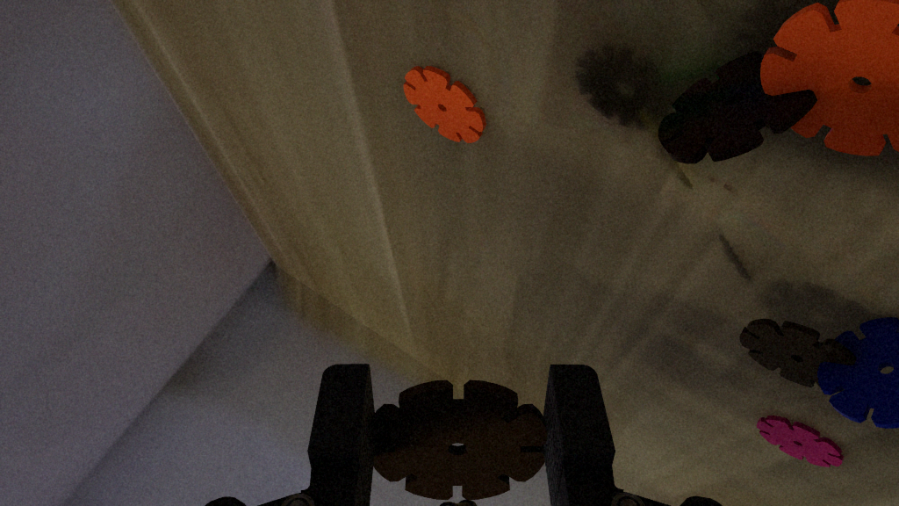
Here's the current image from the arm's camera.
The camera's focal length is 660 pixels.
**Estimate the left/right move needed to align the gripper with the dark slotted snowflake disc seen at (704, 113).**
Right 50 mm.

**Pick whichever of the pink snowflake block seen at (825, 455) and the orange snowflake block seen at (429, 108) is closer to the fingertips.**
The orange snowflake block.

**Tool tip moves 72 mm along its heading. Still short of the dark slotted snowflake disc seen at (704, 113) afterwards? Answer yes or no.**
No.

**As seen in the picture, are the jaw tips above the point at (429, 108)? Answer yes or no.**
No.

